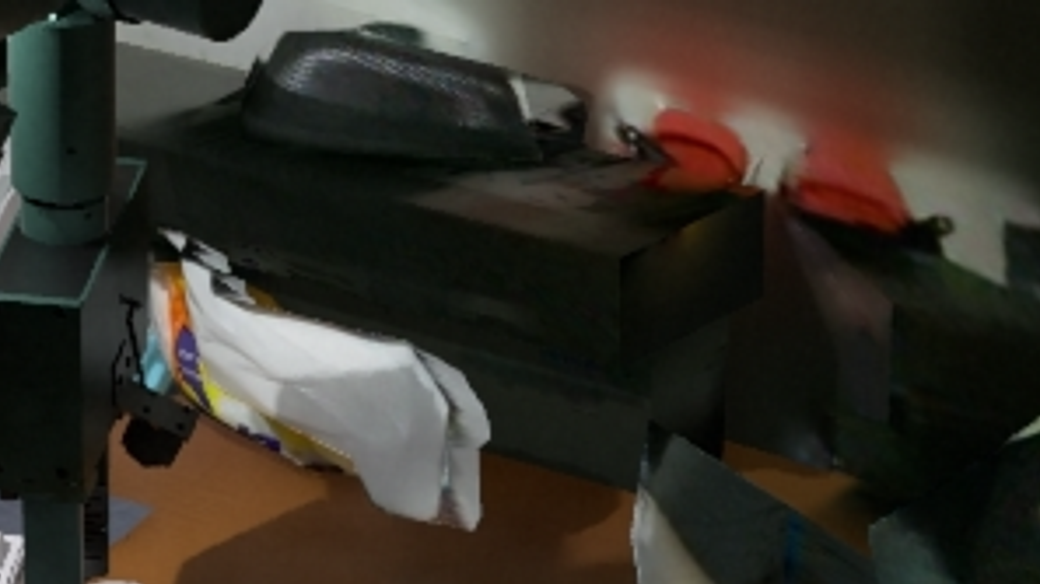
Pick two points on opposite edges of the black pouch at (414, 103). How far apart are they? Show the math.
Physical size ≈ 5.1 cm
Opposite edges: (412, 156), (418, 45)
Size in pixels = √((418 − 412)² + (156 − 45)²) = 111 px
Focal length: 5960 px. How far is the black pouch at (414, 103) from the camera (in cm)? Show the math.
Distance = focal length × physical size / size in pixels = 5960 × 5.1 / 111 = 273.8 cm
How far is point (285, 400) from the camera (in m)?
2.715
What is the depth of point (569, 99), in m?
2.767
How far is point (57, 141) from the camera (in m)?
2.435
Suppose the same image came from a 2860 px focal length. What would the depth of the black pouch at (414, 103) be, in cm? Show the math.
Distance = focal length × physical size / size in pixels = 2860 × 5.1 / 111 = 131.4 cm
